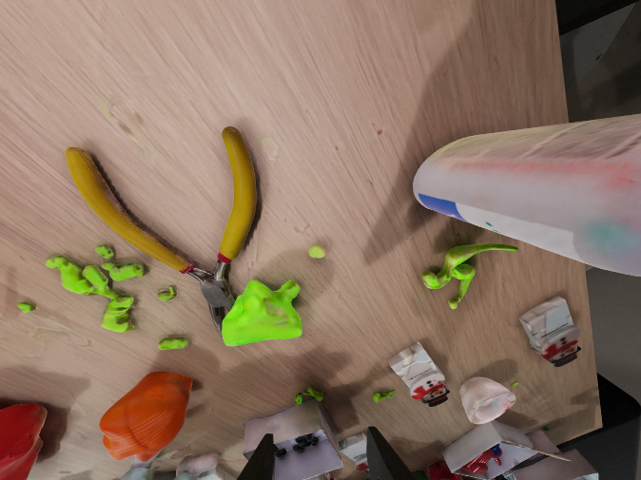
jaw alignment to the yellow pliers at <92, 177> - 4 inches to the left, then 4 inches up
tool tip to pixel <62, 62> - 7 inches
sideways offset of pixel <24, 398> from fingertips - 9 inches to the left
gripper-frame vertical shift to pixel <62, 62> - 6 inches up
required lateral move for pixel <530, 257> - Right
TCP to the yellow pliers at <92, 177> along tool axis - 1 inch
